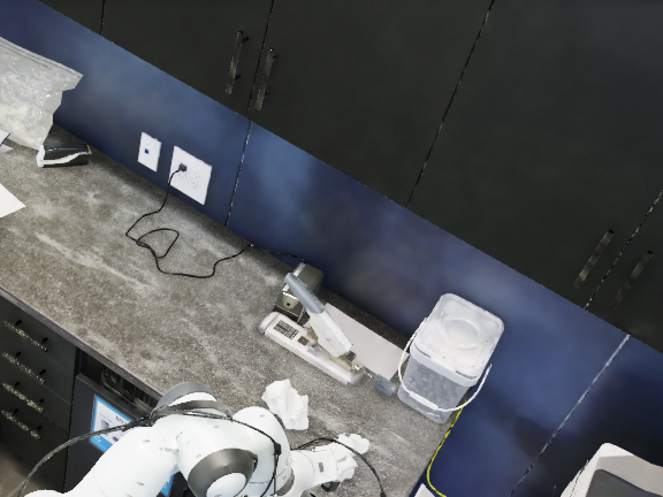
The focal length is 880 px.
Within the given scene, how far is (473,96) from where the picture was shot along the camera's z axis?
1.707m

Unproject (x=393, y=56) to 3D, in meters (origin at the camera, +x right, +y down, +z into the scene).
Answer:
(0.122, -0.381, 1.749)

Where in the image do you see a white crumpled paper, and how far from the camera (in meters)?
[295,403], 2.214 meters

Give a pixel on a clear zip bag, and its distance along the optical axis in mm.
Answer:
(27,117), 2686 mm

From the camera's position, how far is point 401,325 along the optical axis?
2559 millimetres

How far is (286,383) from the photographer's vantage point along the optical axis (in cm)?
224.2

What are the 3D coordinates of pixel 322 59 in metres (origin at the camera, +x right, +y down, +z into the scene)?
(-0.018, -0.395, 1.833)

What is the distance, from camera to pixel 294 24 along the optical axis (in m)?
1.824

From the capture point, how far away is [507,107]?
66.34 inches

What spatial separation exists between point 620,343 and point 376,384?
2.077ft

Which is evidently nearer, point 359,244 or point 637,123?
point 637,123

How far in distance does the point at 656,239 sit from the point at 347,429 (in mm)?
963

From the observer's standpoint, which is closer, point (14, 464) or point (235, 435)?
point (235, 435)

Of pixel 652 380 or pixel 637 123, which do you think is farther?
pixel 652 380

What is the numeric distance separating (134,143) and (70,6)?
2.181ft

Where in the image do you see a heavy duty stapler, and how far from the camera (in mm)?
(344, 368), 2386 mm

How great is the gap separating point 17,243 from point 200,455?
4.226 ft

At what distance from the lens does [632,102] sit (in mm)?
1563

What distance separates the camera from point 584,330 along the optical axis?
2.256 m

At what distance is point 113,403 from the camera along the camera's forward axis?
236.6cm
